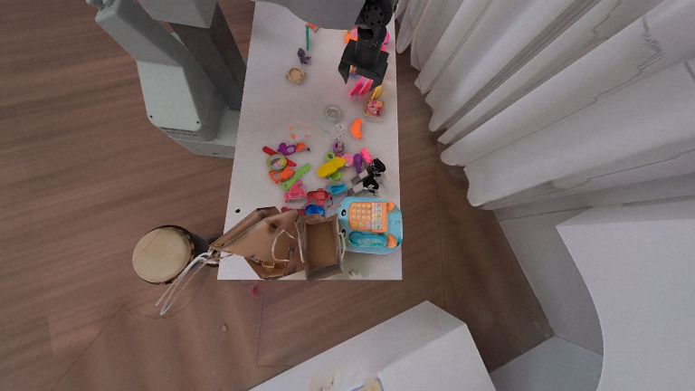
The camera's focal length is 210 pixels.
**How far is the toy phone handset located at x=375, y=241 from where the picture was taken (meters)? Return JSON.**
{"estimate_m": 0.496}

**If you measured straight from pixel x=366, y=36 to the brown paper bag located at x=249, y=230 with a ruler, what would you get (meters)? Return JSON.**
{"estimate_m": 0.443}

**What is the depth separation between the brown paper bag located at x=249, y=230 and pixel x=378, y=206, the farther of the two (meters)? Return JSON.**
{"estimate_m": 0.171}

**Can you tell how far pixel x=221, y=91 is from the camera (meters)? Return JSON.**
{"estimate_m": 0.908}

